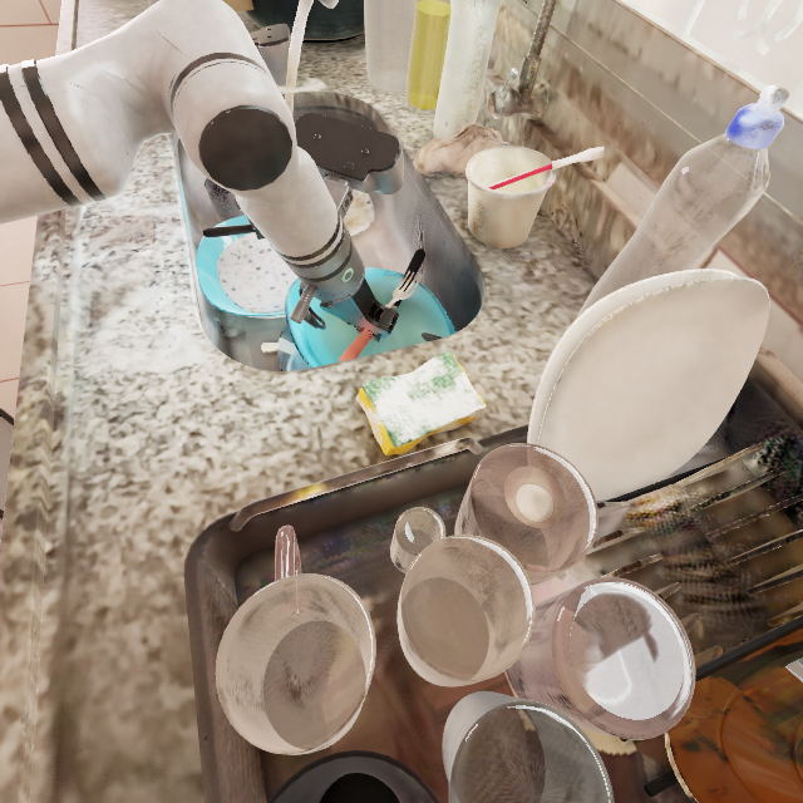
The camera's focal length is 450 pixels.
From the image, the width of the glass at (479, 617) is estimated at 7 cm.
Measured from the camera, the closer of the glass at (479, 617) and the empty clear bottle at (705, 191) is the glass.
Measured in 3D, the distance from the empty clear bottle at (705, 191) to the white plate at (641, 412) is 16 cm.
